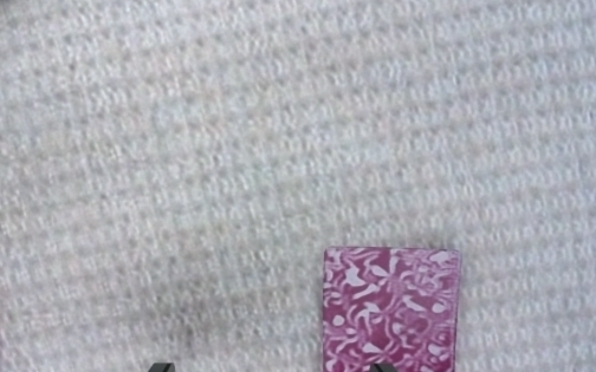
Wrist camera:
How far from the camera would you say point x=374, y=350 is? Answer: 15.6cm.
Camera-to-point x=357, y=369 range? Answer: 15.4cm.
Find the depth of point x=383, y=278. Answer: 15.8cm.
